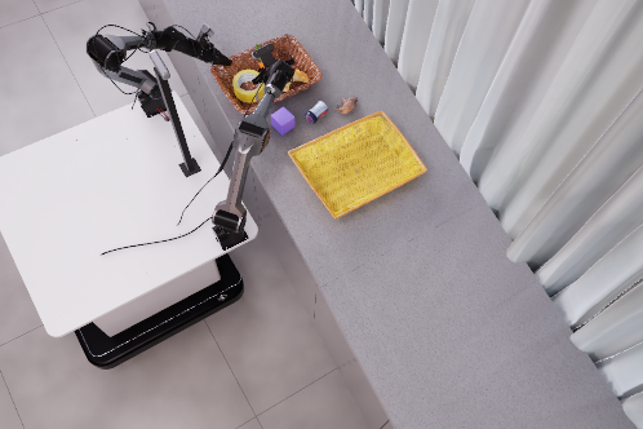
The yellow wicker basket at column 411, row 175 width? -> ~0.38 m
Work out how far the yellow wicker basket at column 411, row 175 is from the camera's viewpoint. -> ~2.18 m
